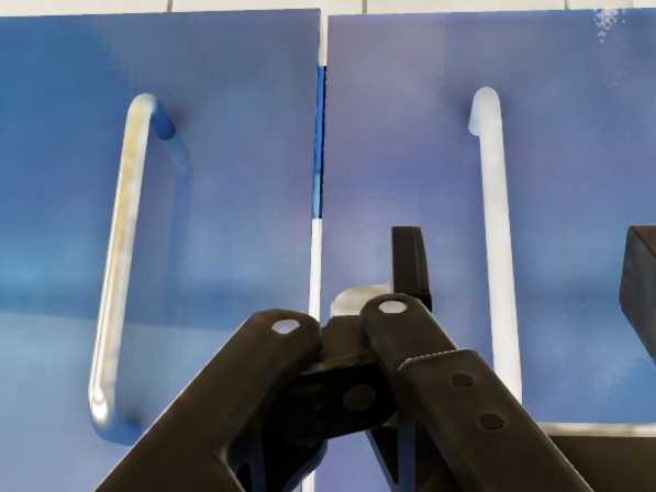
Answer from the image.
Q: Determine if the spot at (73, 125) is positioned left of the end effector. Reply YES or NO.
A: YES
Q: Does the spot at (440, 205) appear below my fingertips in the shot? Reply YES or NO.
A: NO
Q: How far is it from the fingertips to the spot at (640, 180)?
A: 84 millimetres
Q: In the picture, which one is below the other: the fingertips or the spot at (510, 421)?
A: The spot at (510, 421)
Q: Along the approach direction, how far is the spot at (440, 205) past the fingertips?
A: 61 millimetres
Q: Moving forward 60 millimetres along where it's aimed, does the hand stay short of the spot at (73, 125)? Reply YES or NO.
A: YES
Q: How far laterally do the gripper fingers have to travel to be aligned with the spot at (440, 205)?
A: Left: 14 millimetres
